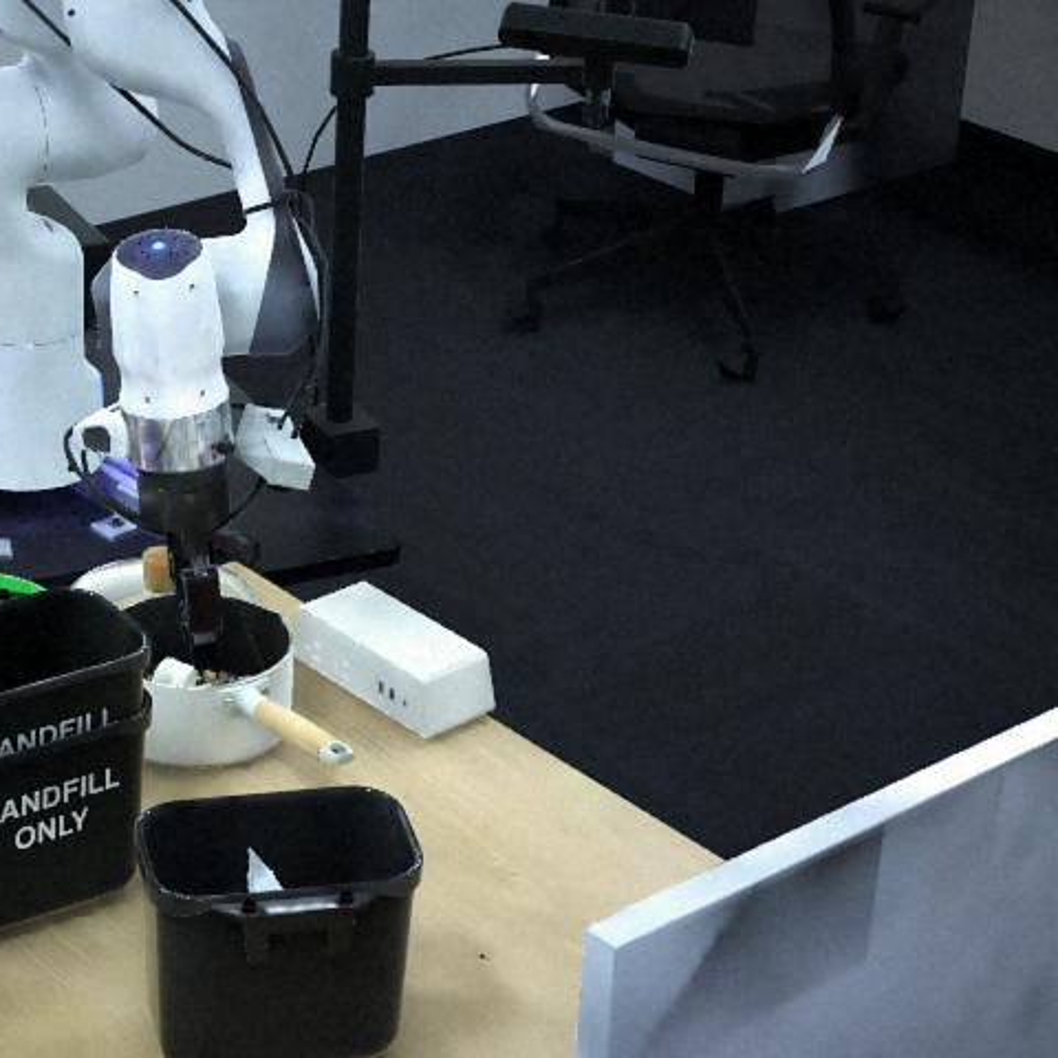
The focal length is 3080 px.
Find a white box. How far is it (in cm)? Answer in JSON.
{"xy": [422, 675], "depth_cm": 255.0}
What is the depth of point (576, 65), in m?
3.004
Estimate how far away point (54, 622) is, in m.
2.336
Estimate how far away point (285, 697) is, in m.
2.538
